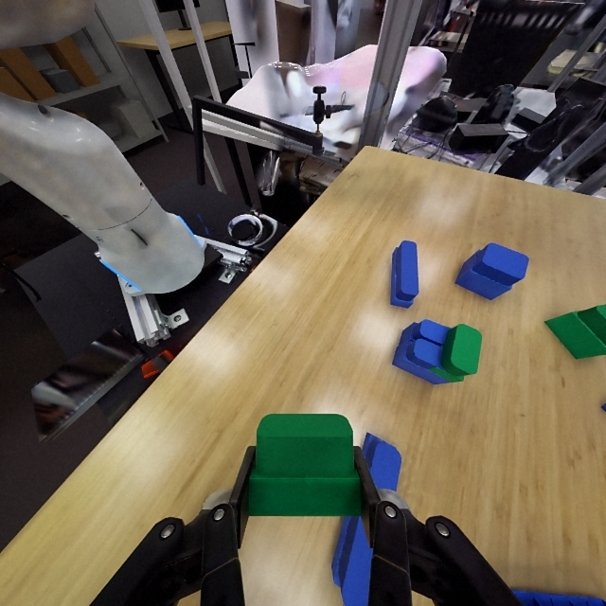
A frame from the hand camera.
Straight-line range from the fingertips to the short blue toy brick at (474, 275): 15.0 inches.
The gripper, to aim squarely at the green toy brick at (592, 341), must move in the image up.
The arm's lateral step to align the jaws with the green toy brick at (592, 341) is 16.1 inches right.
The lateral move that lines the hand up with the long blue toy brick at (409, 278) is 7.0 inches right.
